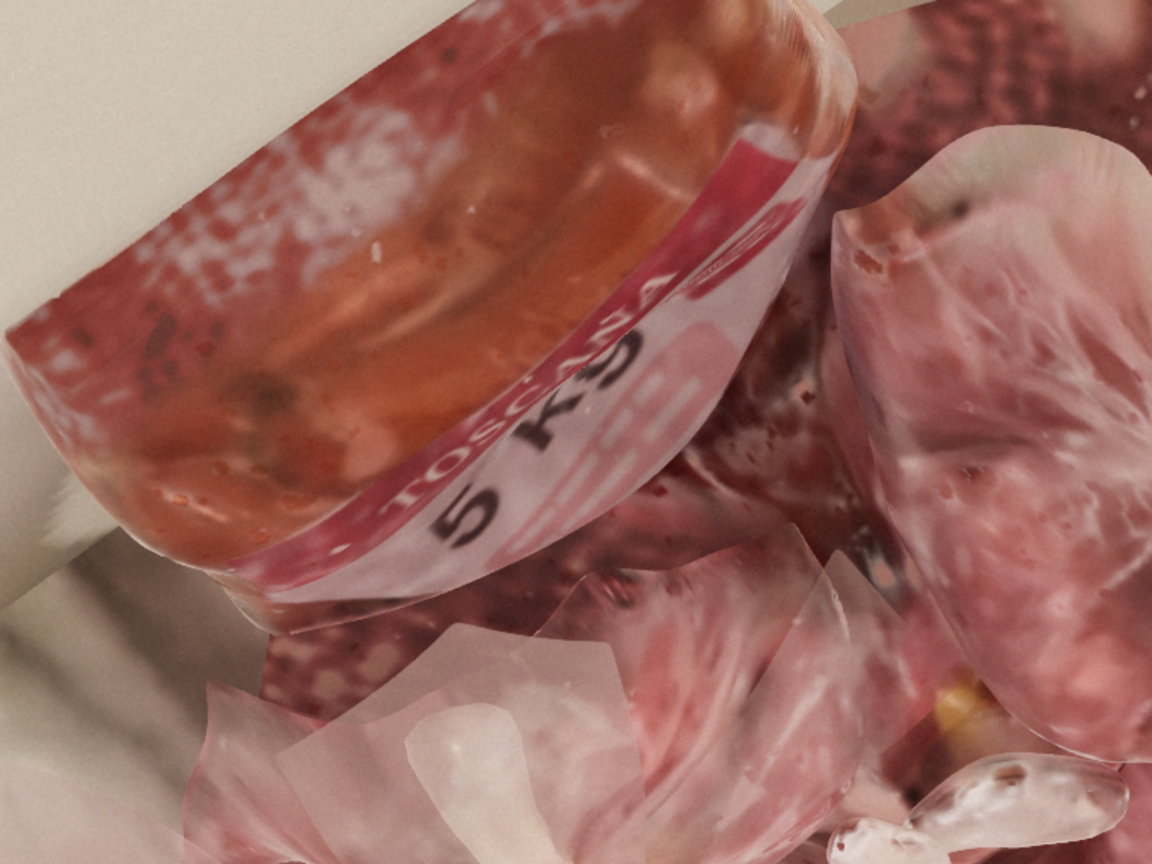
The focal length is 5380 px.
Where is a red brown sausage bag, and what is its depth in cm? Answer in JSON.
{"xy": [370, 445], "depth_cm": 136.7}
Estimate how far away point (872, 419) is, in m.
1.437
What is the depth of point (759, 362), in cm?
147.6
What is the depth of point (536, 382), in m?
1.384
